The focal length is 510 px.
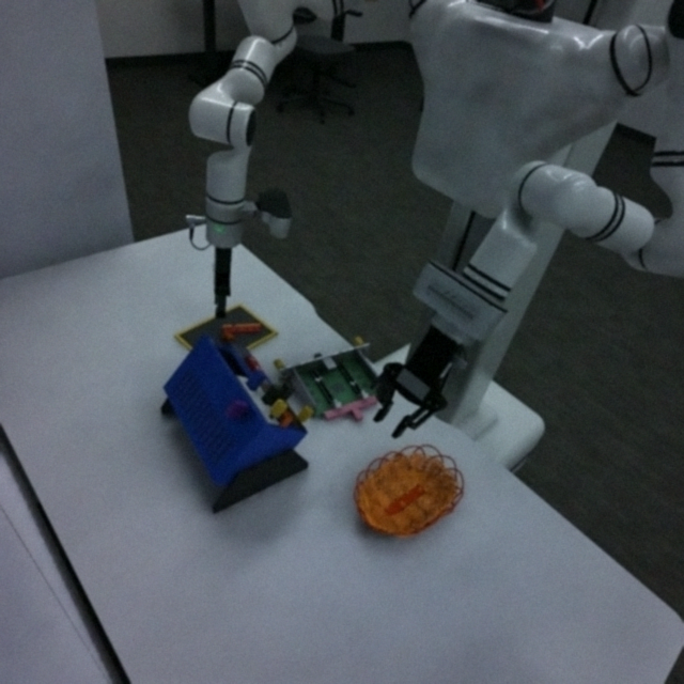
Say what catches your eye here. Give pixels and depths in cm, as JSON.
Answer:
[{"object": "card", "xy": [342, 373], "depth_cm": 90.9}, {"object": "pink t-shaped bar", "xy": [344, 410], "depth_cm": 84.9}, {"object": "blue box", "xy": [238, 445], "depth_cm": 65.4}, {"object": "orange basket", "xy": [395, 529], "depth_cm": 70.9}]

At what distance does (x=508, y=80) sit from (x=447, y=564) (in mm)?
667

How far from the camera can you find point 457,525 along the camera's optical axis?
2.407 feet

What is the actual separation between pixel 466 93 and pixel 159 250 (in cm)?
72.7

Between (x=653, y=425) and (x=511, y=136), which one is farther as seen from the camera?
(x=653, y=425)

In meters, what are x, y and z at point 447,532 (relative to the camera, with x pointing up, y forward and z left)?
(-0.273, 0.723, -0.150)

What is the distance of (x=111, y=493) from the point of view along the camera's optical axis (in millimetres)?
699

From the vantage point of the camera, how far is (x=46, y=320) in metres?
0.927

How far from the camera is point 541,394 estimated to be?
202.9 cm

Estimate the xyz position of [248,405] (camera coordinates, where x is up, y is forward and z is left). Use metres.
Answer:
(-0.083, 0.661, 0.122)

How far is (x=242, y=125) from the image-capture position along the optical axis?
2.240 ft

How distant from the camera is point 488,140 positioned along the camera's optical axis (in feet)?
2.457

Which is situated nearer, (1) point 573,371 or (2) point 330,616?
(2) point 330,616

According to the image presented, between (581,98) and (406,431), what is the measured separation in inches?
21.34

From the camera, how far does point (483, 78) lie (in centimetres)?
71.9

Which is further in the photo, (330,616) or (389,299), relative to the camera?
(389,299)

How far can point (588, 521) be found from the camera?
5.341ft

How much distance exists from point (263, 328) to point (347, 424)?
26.9 centimetres
